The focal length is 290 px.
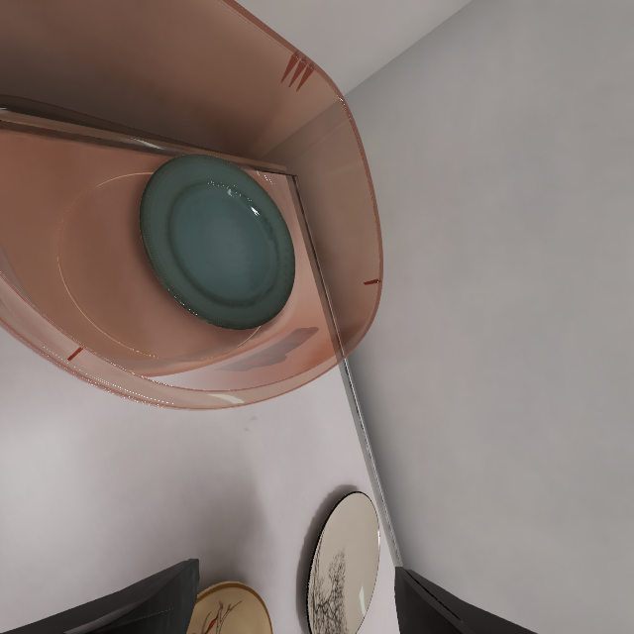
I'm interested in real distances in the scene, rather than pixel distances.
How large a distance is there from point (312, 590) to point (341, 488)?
0.15 metres

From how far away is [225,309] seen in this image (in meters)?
0.36

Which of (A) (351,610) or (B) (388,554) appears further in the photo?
(B) (388,554)

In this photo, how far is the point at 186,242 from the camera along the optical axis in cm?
34.3

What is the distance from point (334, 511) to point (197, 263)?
44.4 centimetres

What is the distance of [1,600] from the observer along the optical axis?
211 mm

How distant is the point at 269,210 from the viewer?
443 mm

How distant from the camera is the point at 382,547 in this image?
608mm

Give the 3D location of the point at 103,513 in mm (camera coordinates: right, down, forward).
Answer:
(-195, 180, 262)

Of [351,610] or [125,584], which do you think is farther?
[351,610]

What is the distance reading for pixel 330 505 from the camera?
0.50 m

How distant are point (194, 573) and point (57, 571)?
0.25m

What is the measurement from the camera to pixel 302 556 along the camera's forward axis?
1.431 feet

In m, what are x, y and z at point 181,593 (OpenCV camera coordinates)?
(-0.041, 0.083, 0.086)

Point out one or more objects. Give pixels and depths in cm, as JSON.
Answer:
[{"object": "plain teal green plate", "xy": [190, 237], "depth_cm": 34.7}, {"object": "grey white plate", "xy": [350, 587], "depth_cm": 49.9}]

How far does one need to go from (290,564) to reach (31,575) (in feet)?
1.02

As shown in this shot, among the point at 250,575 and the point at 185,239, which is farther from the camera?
the point at 250,575

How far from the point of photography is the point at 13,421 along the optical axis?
8.92 inches
